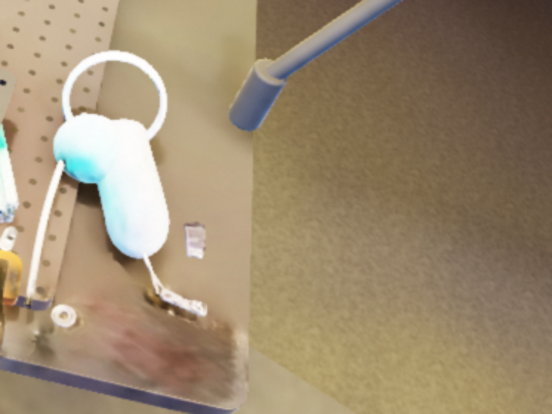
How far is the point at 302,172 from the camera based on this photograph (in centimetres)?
218.3

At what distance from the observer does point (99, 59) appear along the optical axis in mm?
760

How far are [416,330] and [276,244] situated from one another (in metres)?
0.36

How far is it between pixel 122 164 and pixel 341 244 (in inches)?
54.06

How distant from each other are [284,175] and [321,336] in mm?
430

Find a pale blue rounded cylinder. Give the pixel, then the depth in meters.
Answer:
(79, 139), 0.739 meters

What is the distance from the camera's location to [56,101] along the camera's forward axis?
0.81m

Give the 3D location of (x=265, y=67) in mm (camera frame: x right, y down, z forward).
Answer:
(-10, -134, 873)

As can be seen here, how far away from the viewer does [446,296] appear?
213.0 cm

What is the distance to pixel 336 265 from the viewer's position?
203.9 cm

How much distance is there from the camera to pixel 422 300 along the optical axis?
2.09 meters

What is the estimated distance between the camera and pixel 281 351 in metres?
1.83

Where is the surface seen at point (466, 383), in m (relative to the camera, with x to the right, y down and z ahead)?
(0.406, 0.376, 1.989)

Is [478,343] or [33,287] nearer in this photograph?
[33,287]

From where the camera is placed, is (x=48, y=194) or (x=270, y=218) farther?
(x=270, y=218)

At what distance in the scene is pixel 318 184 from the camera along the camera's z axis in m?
2.18

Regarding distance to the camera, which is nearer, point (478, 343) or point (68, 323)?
point (68, 323)

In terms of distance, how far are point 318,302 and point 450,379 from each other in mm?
325
